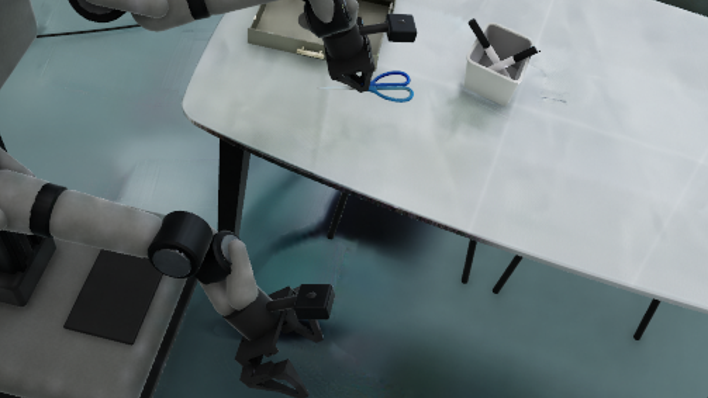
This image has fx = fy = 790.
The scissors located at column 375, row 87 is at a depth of 1.3 m.
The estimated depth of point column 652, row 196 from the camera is 1.3 m.
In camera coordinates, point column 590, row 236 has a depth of 1.2 m.
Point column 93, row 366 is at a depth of 1.6 m.
